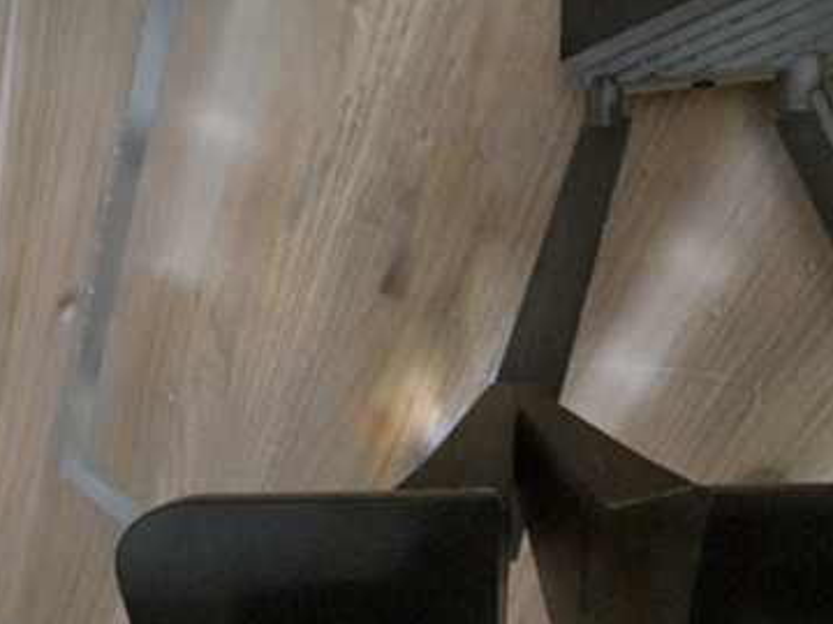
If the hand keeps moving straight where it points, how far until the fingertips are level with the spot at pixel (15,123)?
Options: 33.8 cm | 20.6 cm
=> 20.6 cm
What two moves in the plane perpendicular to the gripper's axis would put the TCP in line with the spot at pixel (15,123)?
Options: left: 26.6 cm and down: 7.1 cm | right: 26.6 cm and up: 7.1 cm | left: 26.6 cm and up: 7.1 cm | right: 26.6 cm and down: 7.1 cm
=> left: 26.6 cm and up: 7.1 cm
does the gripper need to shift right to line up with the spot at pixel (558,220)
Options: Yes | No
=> Yes
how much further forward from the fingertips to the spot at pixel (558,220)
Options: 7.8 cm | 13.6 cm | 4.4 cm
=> 4.4 cm
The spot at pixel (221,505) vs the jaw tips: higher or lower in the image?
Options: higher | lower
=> lower
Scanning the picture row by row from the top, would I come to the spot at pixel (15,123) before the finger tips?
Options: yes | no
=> yes
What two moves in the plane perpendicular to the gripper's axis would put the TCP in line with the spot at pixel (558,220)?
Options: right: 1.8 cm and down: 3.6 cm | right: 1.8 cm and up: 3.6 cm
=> right: 1.8 cm and up: 3.6 cm
